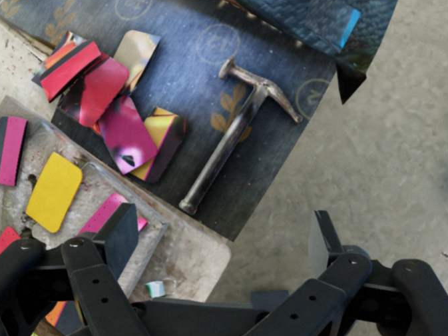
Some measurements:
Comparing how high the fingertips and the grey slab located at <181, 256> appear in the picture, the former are higher.
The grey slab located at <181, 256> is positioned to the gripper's left.
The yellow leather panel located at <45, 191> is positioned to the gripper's left.
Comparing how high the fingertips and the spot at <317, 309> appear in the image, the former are higher.
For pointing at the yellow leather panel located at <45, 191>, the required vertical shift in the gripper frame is down.
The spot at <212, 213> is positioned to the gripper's left.
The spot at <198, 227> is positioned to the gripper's left.
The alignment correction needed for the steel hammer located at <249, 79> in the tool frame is 0.3 inches right and 1.4 inches up.
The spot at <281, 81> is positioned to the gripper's right.
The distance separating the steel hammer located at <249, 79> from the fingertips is 14.7 inches.
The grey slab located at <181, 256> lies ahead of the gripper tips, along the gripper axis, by 10.9 inches.
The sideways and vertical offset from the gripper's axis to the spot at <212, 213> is 1.7 inches left and 6.2 inches down.
